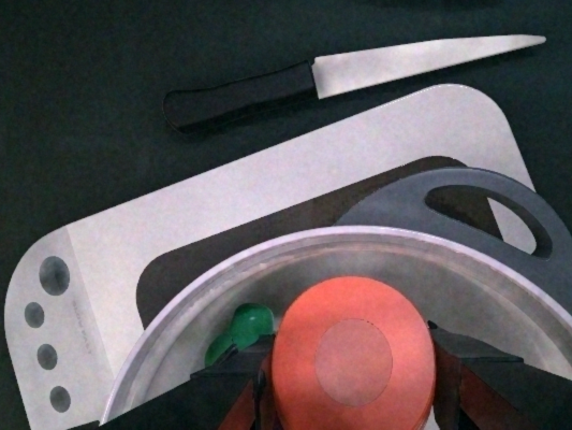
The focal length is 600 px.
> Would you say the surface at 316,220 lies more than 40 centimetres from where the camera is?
no
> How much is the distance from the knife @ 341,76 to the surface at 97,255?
The distance is about 10.3 centimetres.
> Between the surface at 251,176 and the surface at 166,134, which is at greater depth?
I think the surface at 166,134.
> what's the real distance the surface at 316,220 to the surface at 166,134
Best guess: 7.7 centimetres.
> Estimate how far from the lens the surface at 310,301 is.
Approximately 13.4 centimetres.
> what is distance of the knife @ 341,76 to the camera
That's 21.3 centimetres.
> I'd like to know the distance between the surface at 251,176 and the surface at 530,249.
That's roughly 8.7 centimetres.
